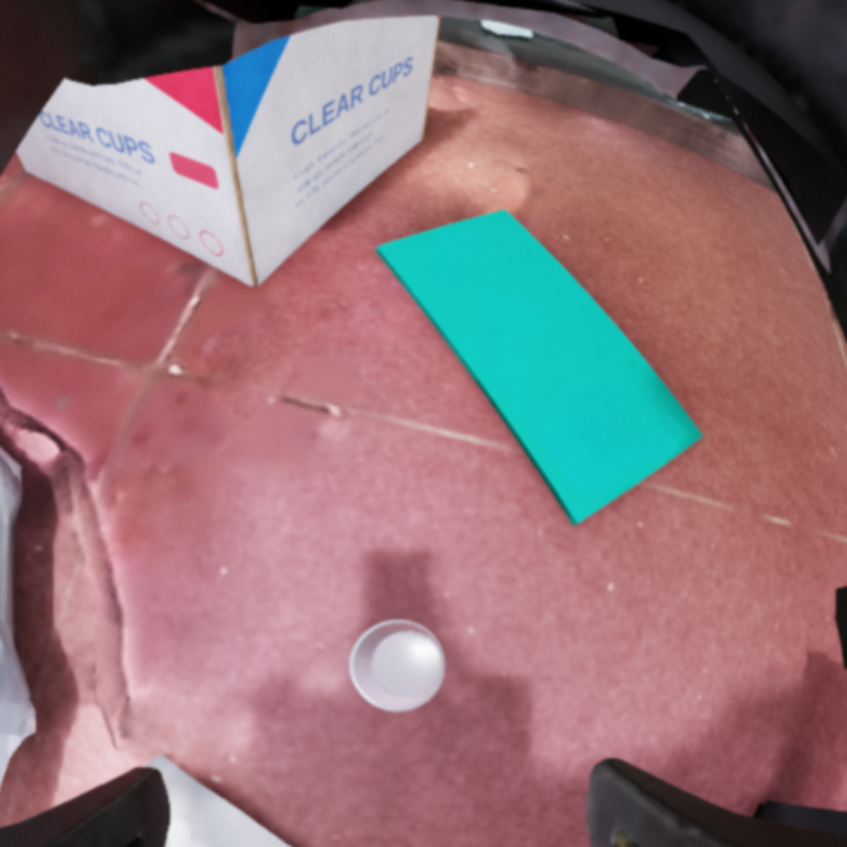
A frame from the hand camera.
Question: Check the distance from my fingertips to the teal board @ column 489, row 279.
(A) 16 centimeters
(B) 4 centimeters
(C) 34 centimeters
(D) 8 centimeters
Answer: (C)

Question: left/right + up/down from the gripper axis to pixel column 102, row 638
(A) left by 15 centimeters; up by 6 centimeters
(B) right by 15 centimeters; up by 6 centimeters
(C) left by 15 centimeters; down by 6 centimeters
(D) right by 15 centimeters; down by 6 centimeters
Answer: (C)

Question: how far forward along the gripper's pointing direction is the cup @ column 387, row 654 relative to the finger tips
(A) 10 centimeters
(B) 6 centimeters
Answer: (A)

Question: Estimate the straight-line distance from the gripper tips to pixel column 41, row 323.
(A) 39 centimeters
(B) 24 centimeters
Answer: (A)

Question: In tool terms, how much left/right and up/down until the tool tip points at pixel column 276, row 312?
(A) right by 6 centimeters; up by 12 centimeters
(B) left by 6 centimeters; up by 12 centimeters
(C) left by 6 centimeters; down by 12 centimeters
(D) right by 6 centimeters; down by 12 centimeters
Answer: (B)

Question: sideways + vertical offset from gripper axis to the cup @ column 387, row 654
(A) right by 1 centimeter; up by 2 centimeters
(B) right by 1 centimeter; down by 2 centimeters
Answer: (B)

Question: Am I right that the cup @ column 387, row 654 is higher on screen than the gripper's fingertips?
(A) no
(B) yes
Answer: (B)

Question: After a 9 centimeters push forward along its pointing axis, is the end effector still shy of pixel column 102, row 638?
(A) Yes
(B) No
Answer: (A)

